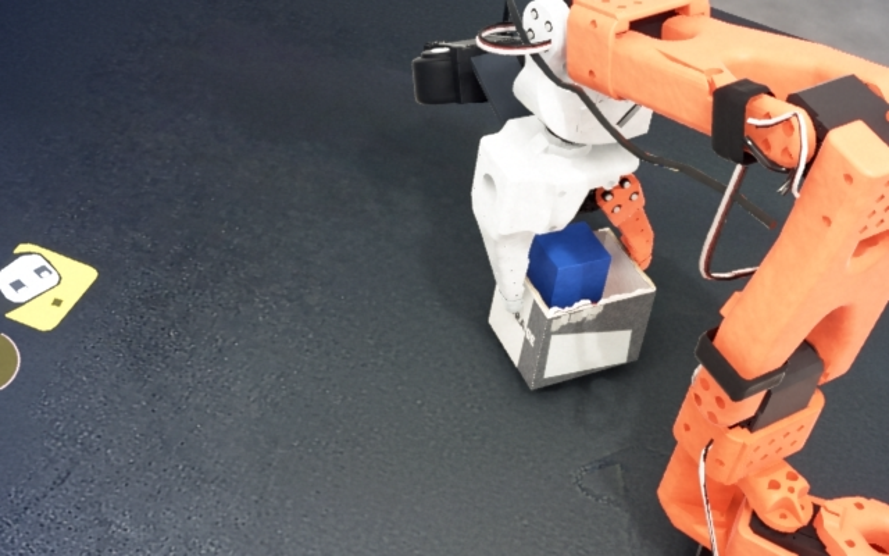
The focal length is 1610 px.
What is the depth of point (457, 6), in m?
1.018
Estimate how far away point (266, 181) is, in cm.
87.8
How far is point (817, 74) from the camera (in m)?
0.601
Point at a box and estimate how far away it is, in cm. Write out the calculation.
Position in the image: (618, 316)
Endpoints: (509, 354), (647, 277)
Span in the image = sqrt((647 - 509)^2 + (354 - 277)^2) = 158 px
True span: about 7.8 cm
Distance from the camera = focal length * true span / span in the image = 1610 * 7.8 / 158 = 79.5 cm
